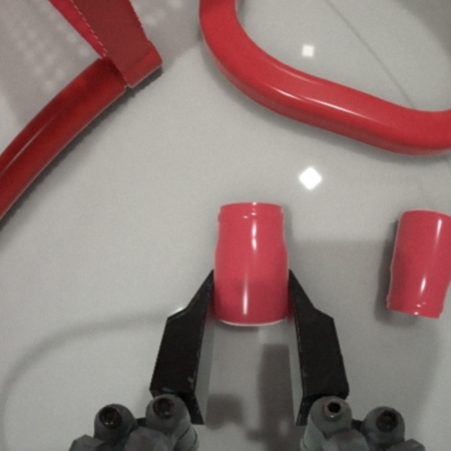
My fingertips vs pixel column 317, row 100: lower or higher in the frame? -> lower
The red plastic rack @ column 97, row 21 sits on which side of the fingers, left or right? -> left
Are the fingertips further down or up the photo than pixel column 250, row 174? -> down
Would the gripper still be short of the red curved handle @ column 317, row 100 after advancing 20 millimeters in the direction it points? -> yes
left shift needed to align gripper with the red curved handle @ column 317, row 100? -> no
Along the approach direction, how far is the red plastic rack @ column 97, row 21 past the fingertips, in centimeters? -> 2.0
